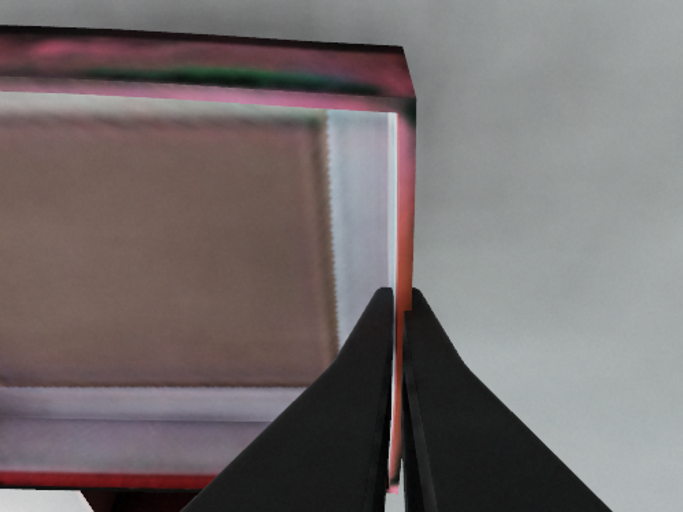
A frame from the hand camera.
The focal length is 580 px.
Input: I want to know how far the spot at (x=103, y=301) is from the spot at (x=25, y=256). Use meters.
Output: 0.018 m
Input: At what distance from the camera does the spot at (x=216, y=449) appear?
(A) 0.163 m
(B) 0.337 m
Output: (A) 0.163 m
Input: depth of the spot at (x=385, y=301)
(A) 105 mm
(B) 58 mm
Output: (A) 105 mm
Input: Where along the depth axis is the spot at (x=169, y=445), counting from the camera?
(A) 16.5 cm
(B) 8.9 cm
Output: (A) 16.5 cm
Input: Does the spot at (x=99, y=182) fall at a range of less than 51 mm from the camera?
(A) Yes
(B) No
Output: (B) No
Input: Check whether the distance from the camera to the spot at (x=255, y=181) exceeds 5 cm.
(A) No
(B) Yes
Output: (B) Yes
